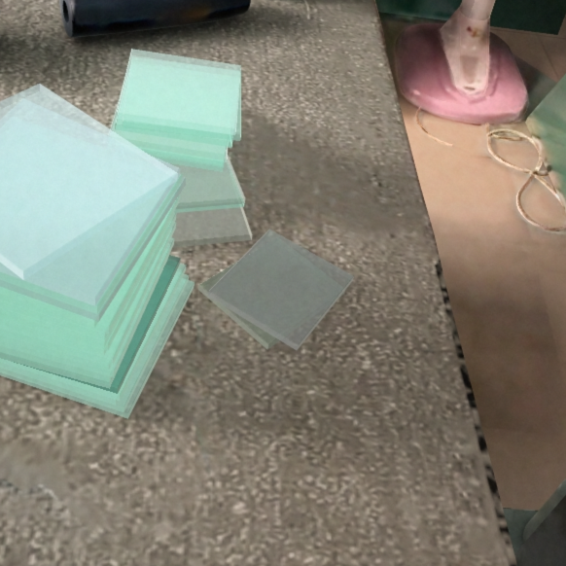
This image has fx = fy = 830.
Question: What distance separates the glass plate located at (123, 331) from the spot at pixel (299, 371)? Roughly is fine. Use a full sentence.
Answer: The distance from the glass plate located at (123, 331) to the spot at pixel (299, 371) is 11 cm.

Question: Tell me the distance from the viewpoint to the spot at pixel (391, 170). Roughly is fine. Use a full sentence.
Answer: The range from the camera to the spot at pixel (391, 170) is 59 cm.

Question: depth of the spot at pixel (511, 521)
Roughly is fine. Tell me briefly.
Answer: The spot at pixel (511, 521) sits 103 cm from the camera.

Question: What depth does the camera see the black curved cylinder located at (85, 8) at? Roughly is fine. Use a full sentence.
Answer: The camera sees the black curved cylinder located at (85, 8) at a depth of 61 cm.

